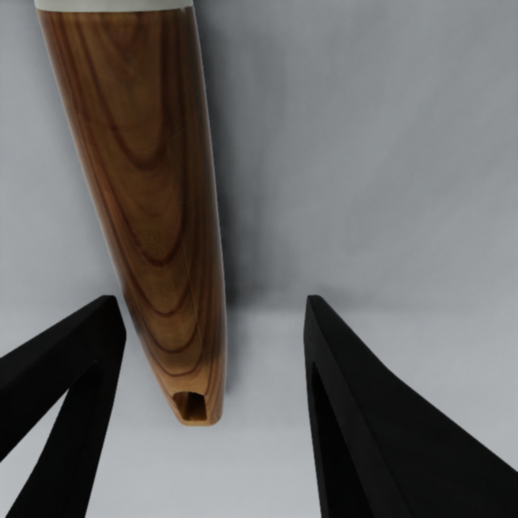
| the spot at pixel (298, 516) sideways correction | Right 3.3 centimeters |
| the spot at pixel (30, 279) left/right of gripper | Left |
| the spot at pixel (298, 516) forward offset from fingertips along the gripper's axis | 1.8 centimeters |
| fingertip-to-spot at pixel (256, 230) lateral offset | Right 1.1 centimeters |
